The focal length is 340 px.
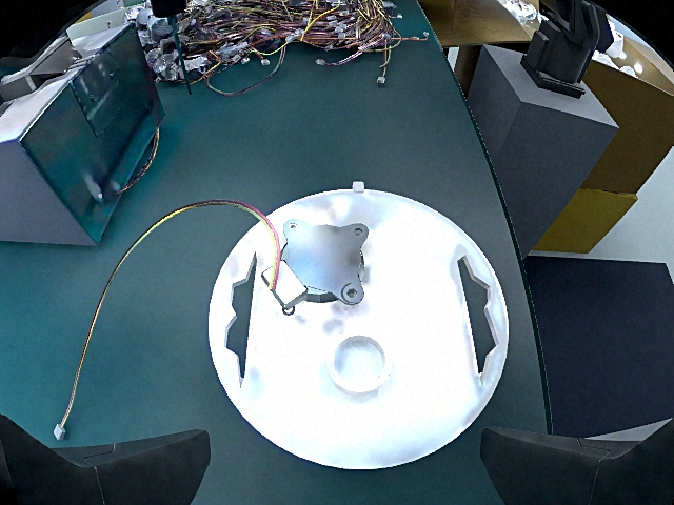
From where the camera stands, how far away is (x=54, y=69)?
0.123 metres

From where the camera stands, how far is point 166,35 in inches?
10.34

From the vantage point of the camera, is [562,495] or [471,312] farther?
[471,312]

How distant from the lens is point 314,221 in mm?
114

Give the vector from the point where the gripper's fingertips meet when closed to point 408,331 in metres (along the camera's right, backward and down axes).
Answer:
(0.017, -0.002, -0.039)

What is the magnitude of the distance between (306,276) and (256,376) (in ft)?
0.105

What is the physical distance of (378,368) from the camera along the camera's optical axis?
0.087m

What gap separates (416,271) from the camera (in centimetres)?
10.4

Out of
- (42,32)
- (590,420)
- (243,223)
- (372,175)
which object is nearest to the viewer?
(42,32)

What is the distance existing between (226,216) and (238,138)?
7.2cm

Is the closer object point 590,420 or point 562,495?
point 562,495

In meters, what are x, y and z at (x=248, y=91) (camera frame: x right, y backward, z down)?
(-0.074, -0.257, -0.134)

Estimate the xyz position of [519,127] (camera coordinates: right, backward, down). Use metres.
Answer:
(0.190, -0.305, -0.129)

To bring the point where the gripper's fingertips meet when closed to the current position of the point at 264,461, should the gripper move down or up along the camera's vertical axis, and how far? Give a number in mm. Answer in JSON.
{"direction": "down", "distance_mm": 26}

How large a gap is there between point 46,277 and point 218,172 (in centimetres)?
13.7

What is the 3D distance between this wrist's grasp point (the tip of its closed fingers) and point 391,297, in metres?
0.051

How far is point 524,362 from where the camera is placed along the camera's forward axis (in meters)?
0.147

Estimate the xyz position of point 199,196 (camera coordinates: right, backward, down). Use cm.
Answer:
(-8.5, -20.0, -3.5)

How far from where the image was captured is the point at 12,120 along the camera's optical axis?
108 millimetres

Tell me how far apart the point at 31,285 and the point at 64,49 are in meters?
0.150

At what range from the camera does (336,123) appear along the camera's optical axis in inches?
9.40

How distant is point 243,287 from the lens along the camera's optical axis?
0.167 metres

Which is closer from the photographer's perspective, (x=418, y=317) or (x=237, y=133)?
(x=418, y=317)

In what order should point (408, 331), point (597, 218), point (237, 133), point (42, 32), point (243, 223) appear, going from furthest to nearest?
point (597, 218) → point (237, 133) → point (243, 223) → point (408, 331) → point (42, 32)

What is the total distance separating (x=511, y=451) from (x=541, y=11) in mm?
427

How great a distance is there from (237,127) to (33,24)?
0.815 ft

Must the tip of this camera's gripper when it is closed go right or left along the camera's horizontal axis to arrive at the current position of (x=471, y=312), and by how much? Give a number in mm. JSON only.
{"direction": "right", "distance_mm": 64}
